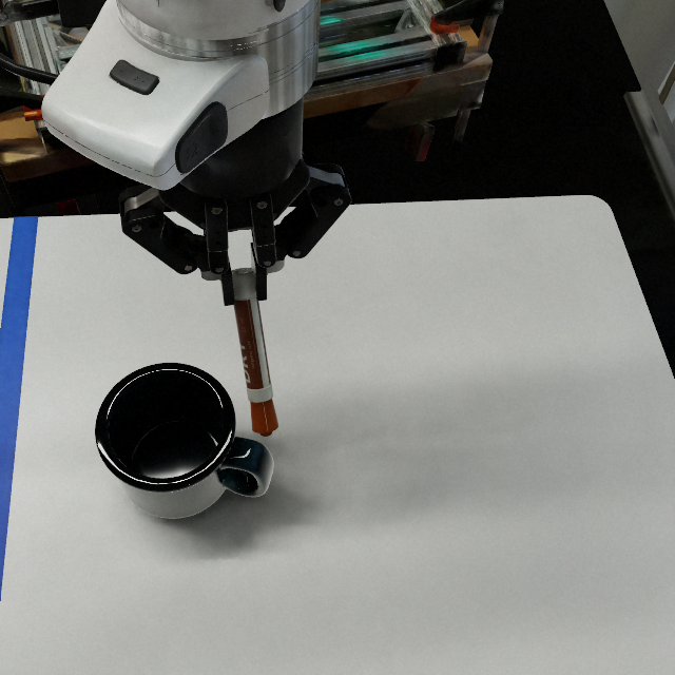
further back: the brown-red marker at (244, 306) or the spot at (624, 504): spot at (624, 504)
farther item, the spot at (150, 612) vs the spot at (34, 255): spot at (34, 255)
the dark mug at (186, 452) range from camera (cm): 64.6
